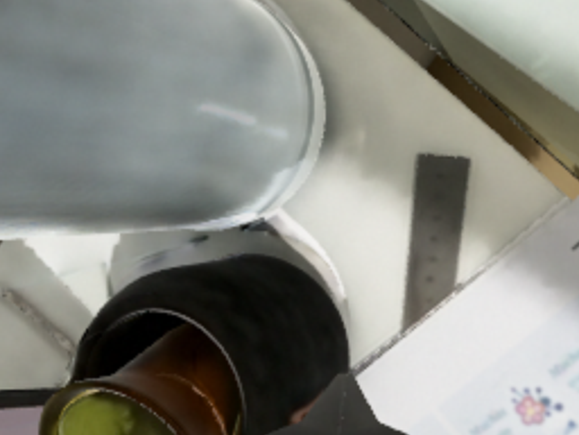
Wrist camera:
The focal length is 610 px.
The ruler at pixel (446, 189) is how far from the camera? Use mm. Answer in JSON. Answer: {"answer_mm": 285}
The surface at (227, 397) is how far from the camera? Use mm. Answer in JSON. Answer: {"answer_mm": 248}
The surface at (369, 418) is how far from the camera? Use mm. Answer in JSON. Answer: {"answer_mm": 109}
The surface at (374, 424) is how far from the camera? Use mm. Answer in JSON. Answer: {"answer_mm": 106}
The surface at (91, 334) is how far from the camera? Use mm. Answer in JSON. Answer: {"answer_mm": 256}
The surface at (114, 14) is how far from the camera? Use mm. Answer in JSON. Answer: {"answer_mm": 164}
